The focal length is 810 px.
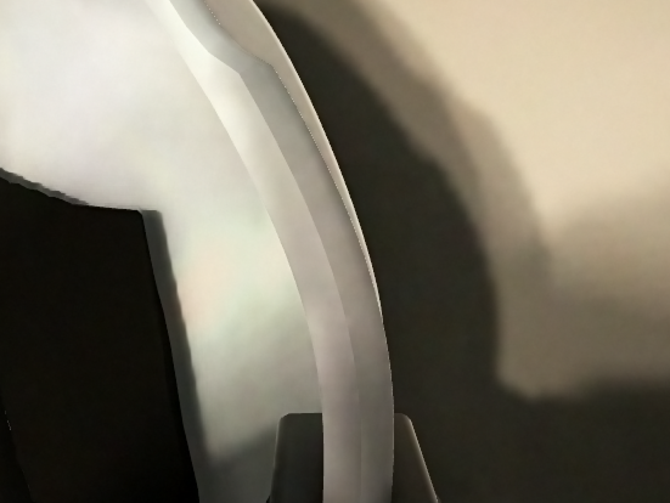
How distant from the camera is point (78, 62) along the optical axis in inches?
6.06

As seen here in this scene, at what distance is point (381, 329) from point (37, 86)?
0.367 feet

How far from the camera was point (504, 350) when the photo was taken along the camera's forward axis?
0.169 m

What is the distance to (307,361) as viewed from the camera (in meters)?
0.134

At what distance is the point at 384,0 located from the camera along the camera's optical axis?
0.556 ft

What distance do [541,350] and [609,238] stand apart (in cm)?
2.6

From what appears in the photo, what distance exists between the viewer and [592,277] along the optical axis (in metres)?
0.158

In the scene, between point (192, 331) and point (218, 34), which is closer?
point (218, 34)

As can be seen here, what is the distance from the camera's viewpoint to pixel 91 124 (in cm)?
15.4

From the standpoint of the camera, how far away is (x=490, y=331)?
0.556 ft

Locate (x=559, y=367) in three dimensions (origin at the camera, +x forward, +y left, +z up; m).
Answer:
(0.164, -0.045, -0.023)

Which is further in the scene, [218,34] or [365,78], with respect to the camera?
[365,78]

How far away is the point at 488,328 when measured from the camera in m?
0.169

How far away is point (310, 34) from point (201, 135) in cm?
5.0

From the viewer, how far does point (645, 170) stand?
15.1 cm

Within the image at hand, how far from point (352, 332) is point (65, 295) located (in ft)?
0.308

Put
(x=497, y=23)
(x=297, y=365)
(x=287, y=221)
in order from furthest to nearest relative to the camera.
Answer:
(x=497, y=23) > (x=297, y=365) > (x=287, y=221)

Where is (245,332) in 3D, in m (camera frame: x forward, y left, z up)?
(0.140, 0.016, -0.014)

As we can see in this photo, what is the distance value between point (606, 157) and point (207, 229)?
75mm

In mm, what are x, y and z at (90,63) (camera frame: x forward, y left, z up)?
(152, 46, 36)

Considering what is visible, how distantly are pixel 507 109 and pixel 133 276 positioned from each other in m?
0.079

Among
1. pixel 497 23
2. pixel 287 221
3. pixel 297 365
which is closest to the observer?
pixel 287 221

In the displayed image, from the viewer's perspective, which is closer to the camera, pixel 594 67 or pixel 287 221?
pixel 287 221
